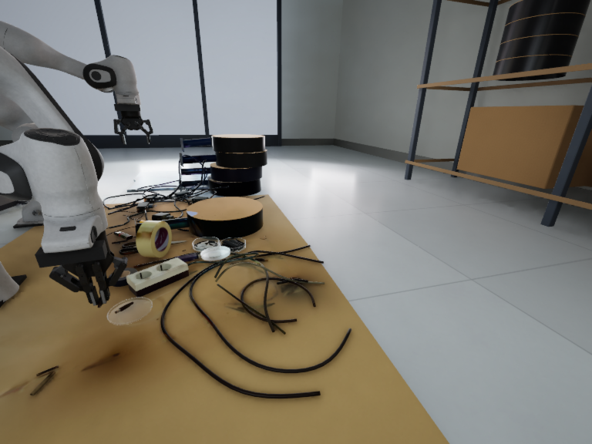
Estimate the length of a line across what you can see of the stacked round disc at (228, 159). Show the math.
Physical size ≈ 37.9 cm
Edges: (199, 161), (267, 158)
Size in pixels = √((267 - 199)² + (161 - 158)²) = 68 px
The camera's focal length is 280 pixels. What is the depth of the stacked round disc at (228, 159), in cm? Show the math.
Distance from the camera = focal length · physical size / size in pixels = 280 · 37.9 / 68 = 156.1 cm
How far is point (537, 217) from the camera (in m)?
1.330
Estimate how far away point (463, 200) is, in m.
1.592
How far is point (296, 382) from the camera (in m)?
0.489
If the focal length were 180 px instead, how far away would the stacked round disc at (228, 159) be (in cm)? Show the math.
Distance from the camera = focal length · physical size / size in pixels = 180 · 37.9 / 68 = 100.3 cm
